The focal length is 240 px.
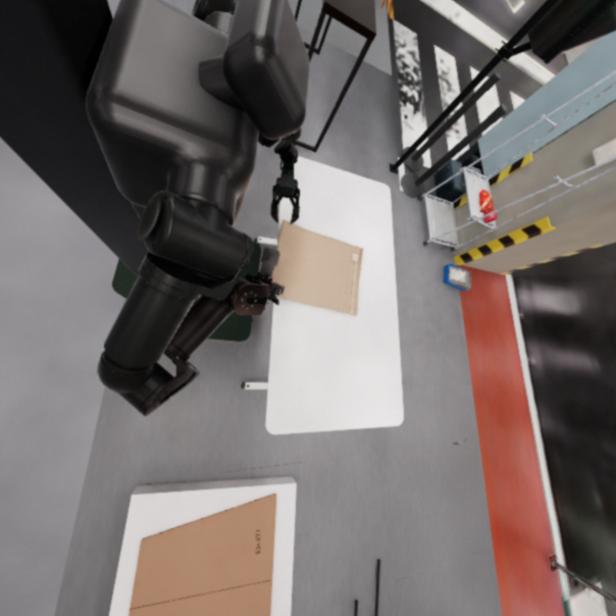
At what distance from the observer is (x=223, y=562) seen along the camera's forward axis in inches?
50.31

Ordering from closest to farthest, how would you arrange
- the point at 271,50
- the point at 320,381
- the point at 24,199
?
the point at 271,50
the point at 320,381
the point at 24,199

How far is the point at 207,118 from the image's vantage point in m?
0.328

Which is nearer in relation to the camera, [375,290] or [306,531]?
[375,290]

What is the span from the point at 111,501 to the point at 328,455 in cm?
123.7

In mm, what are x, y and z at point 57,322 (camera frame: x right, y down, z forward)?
(-1358, 82, 1298)

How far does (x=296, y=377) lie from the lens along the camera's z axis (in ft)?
3.007

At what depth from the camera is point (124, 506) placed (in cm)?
125.8

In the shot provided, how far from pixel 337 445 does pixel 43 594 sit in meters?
1.569

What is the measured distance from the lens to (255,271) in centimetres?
141.4

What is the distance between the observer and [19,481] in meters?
1.140

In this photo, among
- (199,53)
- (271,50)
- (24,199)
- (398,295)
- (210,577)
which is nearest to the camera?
(271,50)

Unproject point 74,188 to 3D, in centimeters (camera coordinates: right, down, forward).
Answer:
(-48.4, -24.9, 49.2)

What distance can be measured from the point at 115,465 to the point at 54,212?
147.2 cm

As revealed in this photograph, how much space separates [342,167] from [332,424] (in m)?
2.248

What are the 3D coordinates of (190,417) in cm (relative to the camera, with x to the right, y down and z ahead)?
(-69.6, 65.4, 143.6)

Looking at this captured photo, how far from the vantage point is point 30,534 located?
112.1 centimetres

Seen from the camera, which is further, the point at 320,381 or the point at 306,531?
the point at 306,531

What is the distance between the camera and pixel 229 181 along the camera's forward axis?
0.360 m

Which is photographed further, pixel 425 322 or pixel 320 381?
pixel 425 322

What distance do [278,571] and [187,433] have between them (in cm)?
91.6

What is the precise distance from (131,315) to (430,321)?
7.911ft

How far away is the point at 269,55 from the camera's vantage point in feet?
0.860
